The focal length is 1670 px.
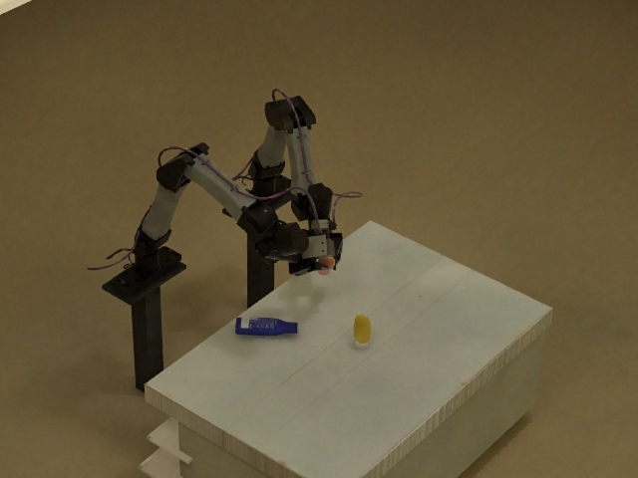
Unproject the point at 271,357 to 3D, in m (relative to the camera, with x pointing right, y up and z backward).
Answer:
(-0.117, -0.293, -4.148)

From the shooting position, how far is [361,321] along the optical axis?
4.13 m

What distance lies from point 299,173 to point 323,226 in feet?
0.68

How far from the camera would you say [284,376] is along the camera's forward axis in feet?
13.41

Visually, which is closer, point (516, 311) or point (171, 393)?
point (171, 393)

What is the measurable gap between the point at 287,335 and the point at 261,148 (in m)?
0.58

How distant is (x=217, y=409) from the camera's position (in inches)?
156.97

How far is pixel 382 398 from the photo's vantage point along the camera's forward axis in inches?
158.75

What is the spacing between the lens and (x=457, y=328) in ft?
13.96

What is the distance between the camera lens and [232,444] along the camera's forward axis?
3929 mm

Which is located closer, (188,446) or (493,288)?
(188,446)

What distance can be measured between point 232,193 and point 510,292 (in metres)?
0.83

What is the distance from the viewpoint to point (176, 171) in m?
4.05

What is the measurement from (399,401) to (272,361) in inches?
13.29

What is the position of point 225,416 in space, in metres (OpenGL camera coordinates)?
(-0.221, -0.422, -3.968)

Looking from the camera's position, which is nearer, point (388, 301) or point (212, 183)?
point (212, 183)

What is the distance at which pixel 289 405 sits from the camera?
4.00 m
